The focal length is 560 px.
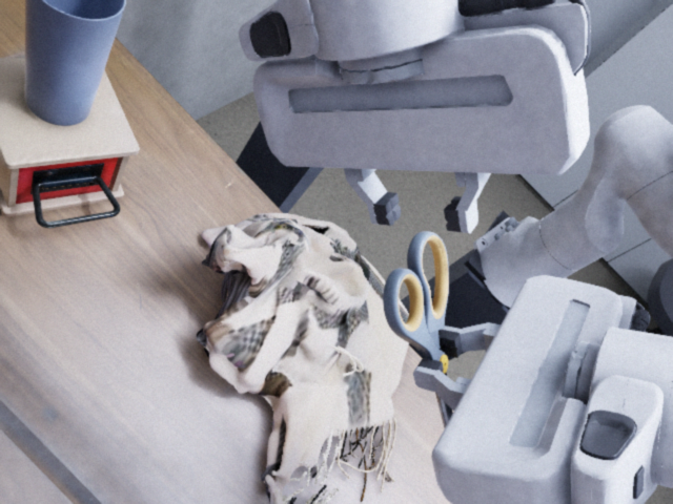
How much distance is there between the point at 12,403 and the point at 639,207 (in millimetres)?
866

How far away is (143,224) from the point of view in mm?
772

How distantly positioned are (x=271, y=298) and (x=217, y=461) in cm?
20.5

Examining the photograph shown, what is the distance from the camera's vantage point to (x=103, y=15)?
23.64 inches

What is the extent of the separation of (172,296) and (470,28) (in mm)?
568

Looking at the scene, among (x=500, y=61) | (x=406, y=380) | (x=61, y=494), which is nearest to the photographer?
(x=500, y=61)

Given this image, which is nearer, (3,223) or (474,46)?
(474,46)

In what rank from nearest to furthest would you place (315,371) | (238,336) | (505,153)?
(505,153) < (238,336) < (315,371)

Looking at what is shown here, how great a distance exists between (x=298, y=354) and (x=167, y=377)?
0.17m

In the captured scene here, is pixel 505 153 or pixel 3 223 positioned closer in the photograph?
pixel 505 153

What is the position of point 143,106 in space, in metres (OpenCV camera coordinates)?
(-0.299, -0.226, 0.868)

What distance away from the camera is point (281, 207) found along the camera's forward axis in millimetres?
1272

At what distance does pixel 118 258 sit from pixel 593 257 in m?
0.74

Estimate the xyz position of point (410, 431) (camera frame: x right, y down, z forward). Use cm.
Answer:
(10.9, 26.4, 82.5)

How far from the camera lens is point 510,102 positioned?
0.920 feet

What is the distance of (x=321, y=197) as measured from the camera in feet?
7.15

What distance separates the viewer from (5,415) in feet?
1.93

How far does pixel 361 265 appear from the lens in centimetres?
86.3

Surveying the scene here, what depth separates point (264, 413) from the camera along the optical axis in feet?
2.39

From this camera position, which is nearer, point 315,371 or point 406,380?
point 315,371

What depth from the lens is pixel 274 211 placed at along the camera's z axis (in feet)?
2.94

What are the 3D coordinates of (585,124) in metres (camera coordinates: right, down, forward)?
(0.128, -0.066, 0.287)

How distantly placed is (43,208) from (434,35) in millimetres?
601
